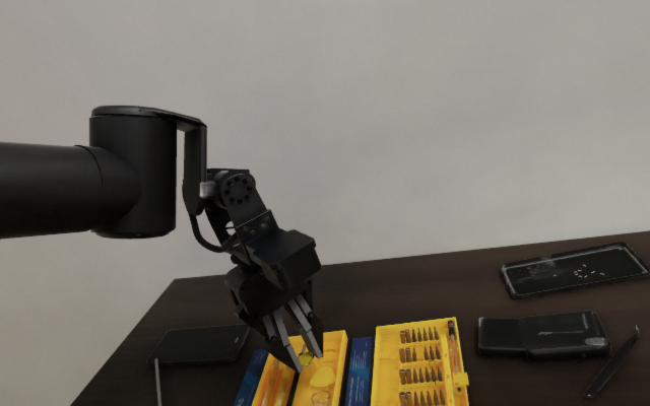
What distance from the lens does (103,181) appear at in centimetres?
40.2

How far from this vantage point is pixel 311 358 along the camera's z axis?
55.6 centimetres

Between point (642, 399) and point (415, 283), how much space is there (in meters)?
0.310

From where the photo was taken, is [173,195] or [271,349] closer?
[173,195]

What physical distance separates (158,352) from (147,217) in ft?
1.183

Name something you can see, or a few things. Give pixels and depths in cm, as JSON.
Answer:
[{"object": "black tweezers", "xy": [606, 374], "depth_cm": 48.1}, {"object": "black phone back cover", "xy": [610, 258], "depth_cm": 63.4}]

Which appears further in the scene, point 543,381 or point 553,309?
point 553,309

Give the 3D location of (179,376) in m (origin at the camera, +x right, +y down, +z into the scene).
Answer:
(-0.203, 0.242, 0.673)

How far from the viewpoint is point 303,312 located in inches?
21.76

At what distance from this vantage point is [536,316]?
21.99 inches

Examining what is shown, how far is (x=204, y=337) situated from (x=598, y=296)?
0.537 metres

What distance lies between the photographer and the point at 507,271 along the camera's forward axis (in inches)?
26.36

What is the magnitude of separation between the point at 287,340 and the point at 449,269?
0.293 m

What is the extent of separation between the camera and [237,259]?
509 mm

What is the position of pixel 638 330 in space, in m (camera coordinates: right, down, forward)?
(0.335, 0.136, 0.515)

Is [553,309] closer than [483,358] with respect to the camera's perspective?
No

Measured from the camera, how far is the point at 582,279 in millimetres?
613

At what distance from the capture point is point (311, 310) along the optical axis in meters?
0.553
